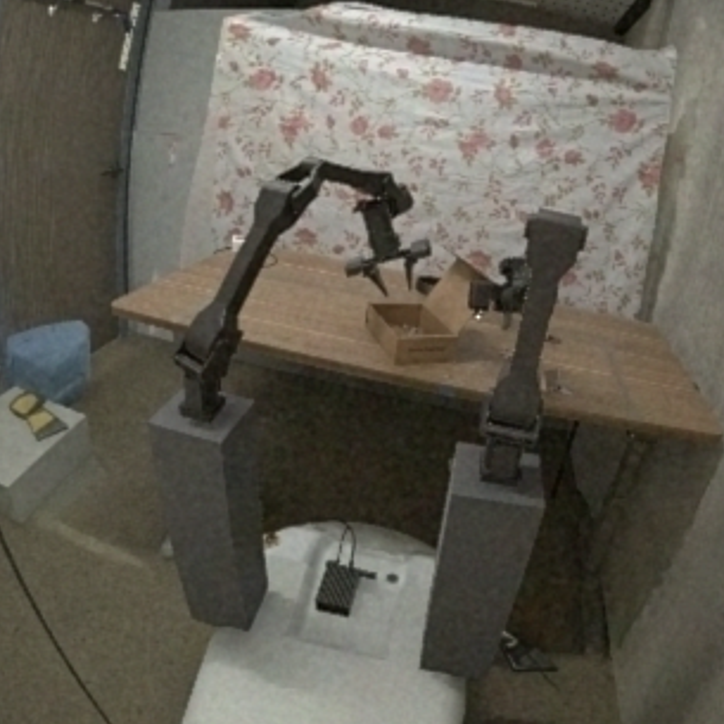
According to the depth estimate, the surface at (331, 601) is 1111 mm from the camera.
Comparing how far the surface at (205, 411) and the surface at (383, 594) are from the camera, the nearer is the surface at (205, 411).
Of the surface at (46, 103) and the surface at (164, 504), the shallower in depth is the surface at (164, 504).
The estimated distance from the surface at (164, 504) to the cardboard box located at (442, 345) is 646 mm.
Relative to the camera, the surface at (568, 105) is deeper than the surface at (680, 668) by 507 mm.
